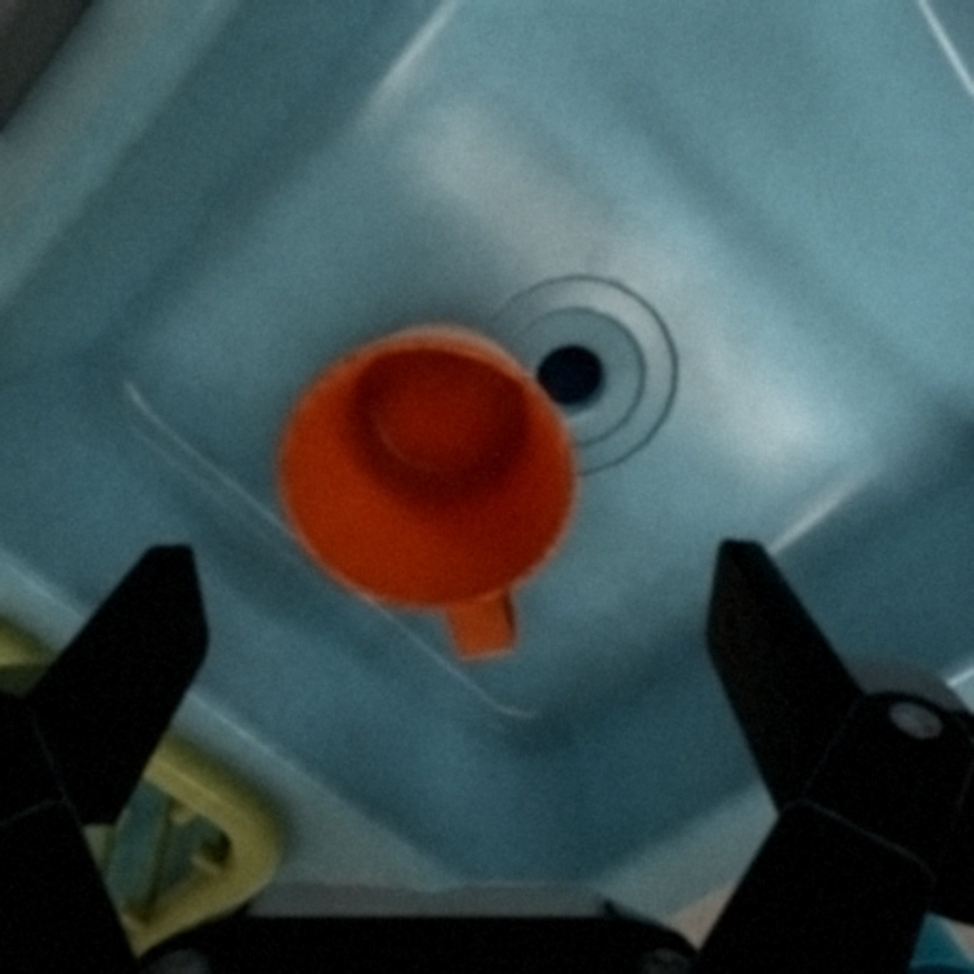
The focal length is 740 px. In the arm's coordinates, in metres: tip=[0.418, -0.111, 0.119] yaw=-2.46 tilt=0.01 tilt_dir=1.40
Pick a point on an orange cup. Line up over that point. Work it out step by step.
Orange cup: at (373, 465)
Where the gripper would land: (467, 449)
Error right in the picture: about -0.022 m
Error up in the picture: about -0.002 m
Picture right, in the arm's axes = (cos(yaw), sin(yaw)) = (cos(-2.46), sin(-2.46)) = (-0.777, -0.630)
Picture up, in the arm's axes = (-sin(yaw), cos(yaw)) = (0.630, -0.777)
Move = error right * picture right + error up * picture up = -0.022 * (-0.777, -0.630) + (-0.002) * (0.630, -0.777) = (0.016, 0.015) m
Goal = tip + move = (0.418, -0.111) + (0.016, 0.015) = (0.434, -0.096) m
Distance to move = sqrt(0.016^2 + 0.015^2) = 0.022 m
Lined up already (within 0.02 m)? 0.022 >= 0.02, so no
